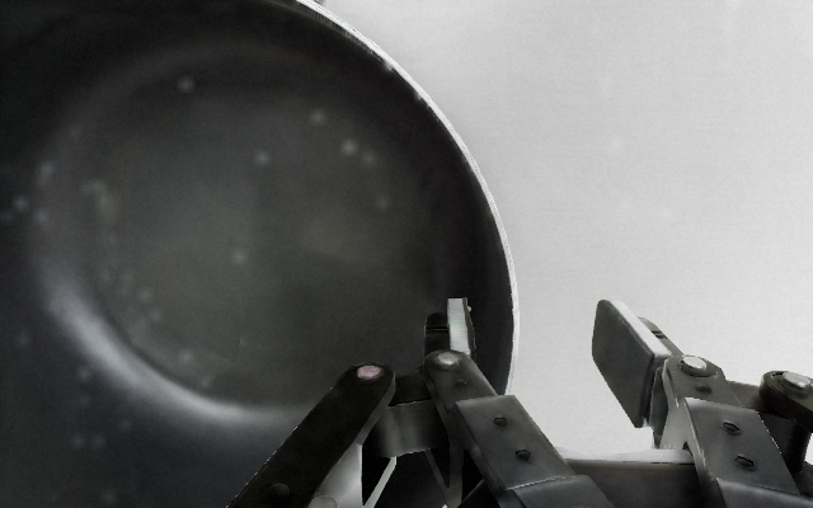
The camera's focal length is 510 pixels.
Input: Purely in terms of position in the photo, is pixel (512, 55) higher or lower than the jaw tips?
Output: Higher
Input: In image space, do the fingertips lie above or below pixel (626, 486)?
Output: Above
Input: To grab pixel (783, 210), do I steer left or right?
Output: Right
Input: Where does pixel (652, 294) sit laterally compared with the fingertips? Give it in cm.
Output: 8.9 centimetres right
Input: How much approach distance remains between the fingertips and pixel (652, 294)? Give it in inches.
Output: 4.3 inches
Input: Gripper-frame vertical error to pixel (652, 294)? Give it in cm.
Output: 3.6 centimetres down
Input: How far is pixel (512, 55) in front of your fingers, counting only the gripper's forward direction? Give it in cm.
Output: 11.1 centimetres
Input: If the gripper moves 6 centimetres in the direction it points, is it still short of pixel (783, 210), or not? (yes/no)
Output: Yes
